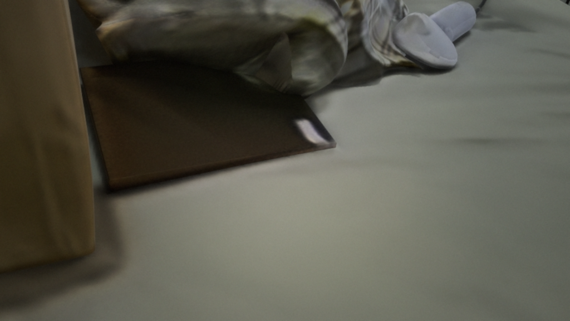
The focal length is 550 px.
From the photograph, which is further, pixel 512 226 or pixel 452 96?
pixel 452 96

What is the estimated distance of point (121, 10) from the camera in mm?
445

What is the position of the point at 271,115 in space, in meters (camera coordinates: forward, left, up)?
(0.432, 0.010, 0.035)

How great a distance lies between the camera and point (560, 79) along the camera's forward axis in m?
0.537

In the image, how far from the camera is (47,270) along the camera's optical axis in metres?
0.312

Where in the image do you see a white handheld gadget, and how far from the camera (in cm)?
[418, 39], 51.1 cm

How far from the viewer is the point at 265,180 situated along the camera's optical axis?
38.2 centimetres

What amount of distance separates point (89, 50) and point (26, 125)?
0.276 meters

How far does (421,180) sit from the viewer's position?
1.304ft

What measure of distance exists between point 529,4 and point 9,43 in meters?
0.633

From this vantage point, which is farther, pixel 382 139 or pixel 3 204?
pixel 382 139

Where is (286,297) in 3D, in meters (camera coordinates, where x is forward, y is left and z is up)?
(0.308, -0.001, -0.076)

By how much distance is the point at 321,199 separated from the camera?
1.217 feet

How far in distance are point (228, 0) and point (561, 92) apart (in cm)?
32.2

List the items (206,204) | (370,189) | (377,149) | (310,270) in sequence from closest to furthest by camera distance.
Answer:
1. (310,270)
2. (206,204)
3. (370,189)
4. (377,149)

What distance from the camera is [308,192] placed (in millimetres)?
375

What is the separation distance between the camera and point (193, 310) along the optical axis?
0.296 meters

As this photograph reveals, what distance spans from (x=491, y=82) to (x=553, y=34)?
161mm
